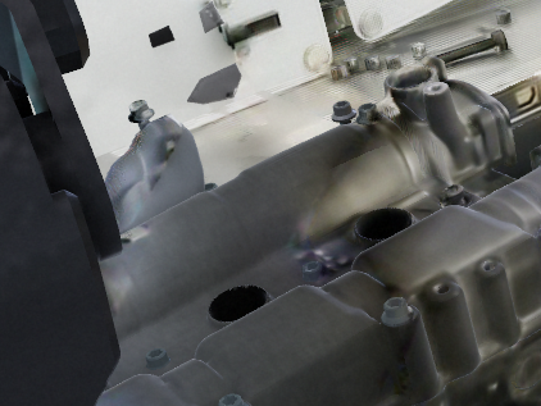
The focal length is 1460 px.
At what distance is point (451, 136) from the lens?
28.06 inches

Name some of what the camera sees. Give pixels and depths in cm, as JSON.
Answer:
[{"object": "long bolt", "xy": [458, 54], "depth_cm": 129.3}]

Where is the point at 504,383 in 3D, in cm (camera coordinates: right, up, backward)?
(10.3, -8.0, -64.1)

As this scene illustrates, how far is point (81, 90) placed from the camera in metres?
1.29

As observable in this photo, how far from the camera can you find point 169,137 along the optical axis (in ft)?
2.32

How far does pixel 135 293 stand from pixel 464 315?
0.15 metres

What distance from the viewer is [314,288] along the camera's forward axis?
0.63m

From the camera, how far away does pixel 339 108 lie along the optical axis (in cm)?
74.2

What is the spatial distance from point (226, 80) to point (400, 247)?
0.71 m

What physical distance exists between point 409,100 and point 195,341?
0.570 ft

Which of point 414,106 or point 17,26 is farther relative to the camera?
point 414,106

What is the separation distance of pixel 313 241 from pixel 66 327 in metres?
0.39

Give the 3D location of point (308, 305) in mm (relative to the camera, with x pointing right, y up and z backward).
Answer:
(16, -43, -614)

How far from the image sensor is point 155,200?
706mm

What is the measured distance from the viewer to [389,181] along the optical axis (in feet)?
2.33

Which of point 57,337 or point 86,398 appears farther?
point 86,398

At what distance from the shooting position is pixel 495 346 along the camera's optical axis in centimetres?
62.6

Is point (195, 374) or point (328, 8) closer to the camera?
point (195, 374)
